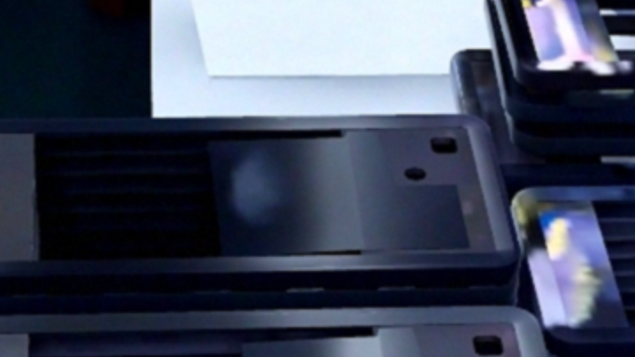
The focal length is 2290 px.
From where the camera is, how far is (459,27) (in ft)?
2.986

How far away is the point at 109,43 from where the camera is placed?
223.0cm

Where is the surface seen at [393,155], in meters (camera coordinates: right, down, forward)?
(0.023, -0.007, 0.693)

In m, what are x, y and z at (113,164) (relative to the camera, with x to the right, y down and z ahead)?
(-0.063, -0.004, 0.707)

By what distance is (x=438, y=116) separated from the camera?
0.710 meters

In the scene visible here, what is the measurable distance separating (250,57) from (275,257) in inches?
9.66

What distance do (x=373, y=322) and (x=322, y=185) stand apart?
2.53 inches

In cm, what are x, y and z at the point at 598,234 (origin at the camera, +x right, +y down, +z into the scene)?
(8.8, 1.8, 71.4)

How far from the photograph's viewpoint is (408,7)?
0.920m

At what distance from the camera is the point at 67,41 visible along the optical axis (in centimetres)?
222.9

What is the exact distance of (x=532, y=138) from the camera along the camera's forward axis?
75.2 cm

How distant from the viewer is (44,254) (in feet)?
2.388

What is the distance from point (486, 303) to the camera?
2.158ft

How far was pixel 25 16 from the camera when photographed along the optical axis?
2.262 metres

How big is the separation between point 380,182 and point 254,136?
0.049 metres

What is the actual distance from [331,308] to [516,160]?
13.5 centimetres
